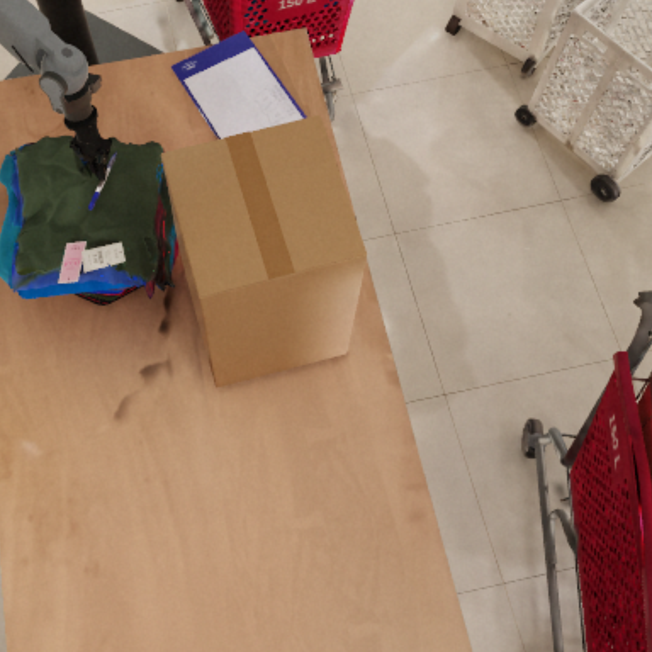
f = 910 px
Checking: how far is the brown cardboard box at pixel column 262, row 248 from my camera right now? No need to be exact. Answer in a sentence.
The camera is 6 feet from the brown cardboard box at pixel column 262, row 248.
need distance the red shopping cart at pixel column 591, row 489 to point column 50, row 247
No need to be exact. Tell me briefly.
Around 5 feet, point to point.
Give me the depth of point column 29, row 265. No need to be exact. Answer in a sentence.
That's 7 feet.
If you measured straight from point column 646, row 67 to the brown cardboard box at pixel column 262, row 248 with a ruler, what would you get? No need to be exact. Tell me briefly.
Around 5 feet, point to point.
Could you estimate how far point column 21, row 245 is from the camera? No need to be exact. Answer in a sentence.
That's 7 feet.
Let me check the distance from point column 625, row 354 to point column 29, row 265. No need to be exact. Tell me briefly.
Roughly 4 feet.
